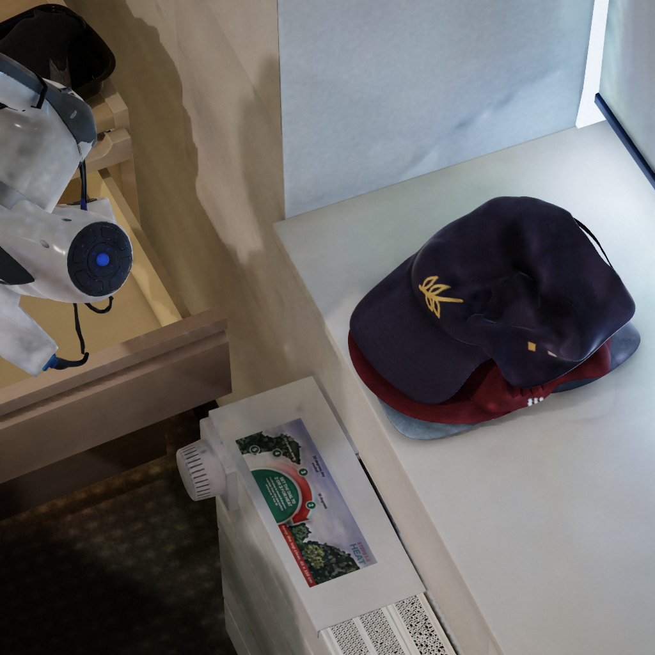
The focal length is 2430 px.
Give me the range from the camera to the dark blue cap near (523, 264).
2.36 m.
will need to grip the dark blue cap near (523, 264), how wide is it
0.25 m.
